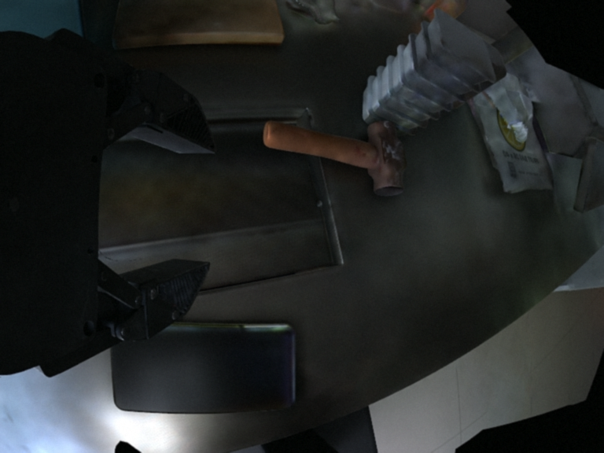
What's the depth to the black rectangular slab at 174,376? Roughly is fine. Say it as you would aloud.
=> twenty-one centimetres
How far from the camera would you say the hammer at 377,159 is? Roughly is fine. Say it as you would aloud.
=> thirty-one centimetres
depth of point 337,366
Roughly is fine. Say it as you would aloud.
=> twenty-eight centimetres
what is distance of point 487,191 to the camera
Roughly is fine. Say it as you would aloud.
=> forty-one centimetres
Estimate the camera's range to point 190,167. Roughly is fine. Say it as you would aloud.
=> twenty-nine centimetres
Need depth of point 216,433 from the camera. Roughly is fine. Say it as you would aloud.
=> twenty-two centimetres
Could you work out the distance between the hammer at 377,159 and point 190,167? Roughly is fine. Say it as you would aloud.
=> nineteen centimetres
